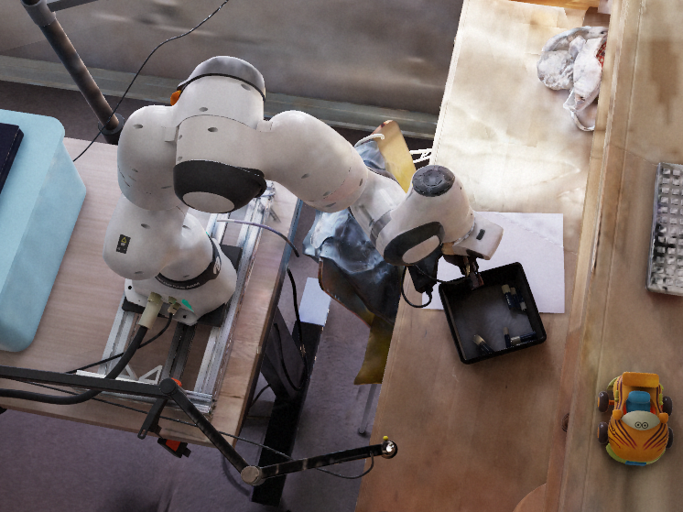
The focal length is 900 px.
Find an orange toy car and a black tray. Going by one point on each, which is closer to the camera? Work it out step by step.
Orange toy car: at (630, 444), depth ≈ 118.6 cm
Black tray: at (482, 316), depth ≈ 176.5 cm
Depths: 118.6 < 176.5
Closer to the camera: orange toy car
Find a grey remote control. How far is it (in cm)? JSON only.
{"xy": [660, 264], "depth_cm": 130.8}
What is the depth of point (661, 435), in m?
1.184
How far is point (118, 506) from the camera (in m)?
2.441
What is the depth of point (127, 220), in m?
1.441
